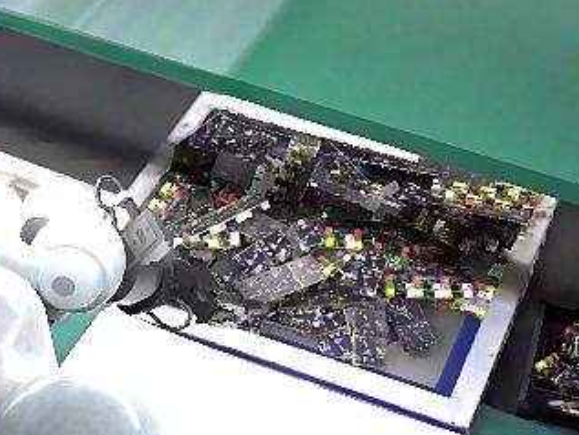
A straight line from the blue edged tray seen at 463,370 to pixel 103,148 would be 61 centimetres long.
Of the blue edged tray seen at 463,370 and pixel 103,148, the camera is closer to the blue edged tray seen at 463,370.
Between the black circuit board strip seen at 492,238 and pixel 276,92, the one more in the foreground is pixel 276,92.
